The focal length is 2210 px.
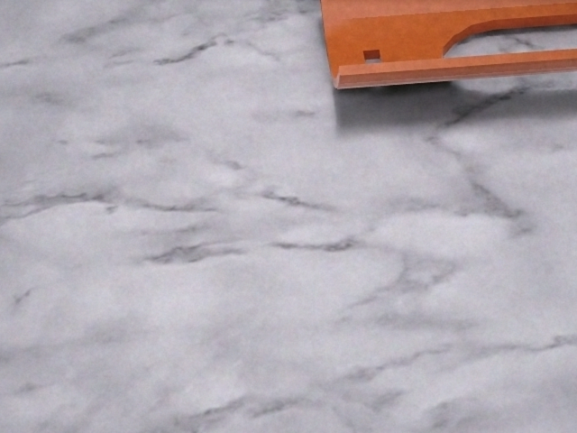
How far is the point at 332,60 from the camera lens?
88.8 cm

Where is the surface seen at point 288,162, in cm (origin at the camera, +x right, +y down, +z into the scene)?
(0.0, -2.0, 82.9)

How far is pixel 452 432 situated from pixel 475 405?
0.052ft

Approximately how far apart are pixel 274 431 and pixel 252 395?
0.81 inches

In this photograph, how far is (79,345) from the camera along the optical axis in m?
0.733

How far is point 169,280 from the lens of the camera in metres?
0.765

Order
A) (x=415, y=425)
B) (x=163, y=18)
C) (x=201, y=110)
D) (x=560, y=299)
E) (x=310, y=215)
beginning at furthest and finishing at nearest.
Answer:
(x=163, y=18), (x=201, y=110), (x=310, y=215), (x=560, y=299), (x=415, y=425)

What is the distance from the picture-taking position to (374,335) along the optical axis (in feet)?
2.399

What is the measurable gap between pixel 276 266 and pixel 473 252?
0.069m

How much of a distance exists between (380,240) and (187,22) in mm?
192

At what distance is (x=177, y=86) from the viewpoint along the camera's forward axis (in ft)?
2.901

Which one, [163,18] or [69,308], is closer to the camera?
[69,308]

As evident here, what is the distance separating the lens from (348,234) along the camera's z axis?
0.785m

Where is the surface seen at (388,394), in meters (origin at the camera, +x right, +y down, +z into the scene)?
(0.032, 0.057, 0.703)

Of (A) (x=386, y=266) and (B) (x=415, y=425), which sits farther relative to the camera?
(A) (x=386, y=266)

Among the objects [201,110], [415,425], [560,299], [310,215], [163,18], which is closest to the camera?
[415,425]

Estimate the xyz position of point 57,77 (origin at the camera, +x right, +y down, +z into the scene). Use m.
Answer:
(-0.093, -0.056, 0.895)

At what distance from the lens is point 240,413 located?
0.698 meters

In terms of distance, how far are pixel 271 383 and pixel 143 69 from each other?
0.225m

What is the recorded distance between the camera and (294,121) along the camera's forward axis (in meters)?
0.856

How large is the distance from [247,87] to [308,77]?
0.083 feet

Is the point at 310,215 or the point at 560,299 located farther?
the point at 310,215

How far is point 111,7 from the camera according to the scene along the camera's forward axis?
3.106ft
